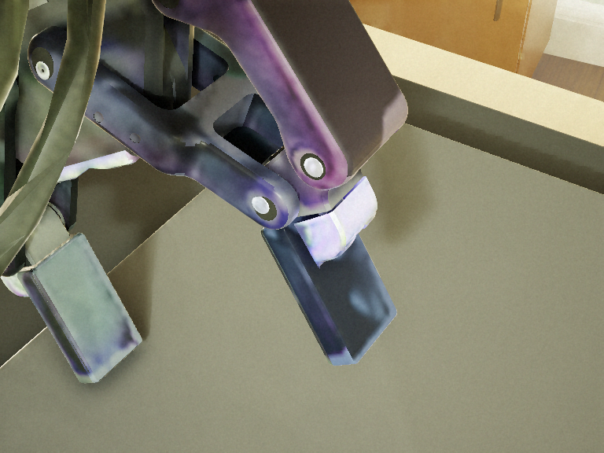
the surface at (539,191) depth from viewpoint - 0.412 meters
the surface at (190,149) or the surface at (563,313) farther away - The surface at (563,313)
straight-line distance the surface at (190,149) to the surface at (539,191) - 0.197 meters
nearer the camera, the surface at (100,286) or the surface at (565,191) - The surface at (100,286)
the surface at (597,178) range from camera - 0.459 meters
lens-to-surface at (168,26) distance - 0.260 meters
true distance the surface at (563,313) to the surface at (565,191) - 0.065 meters
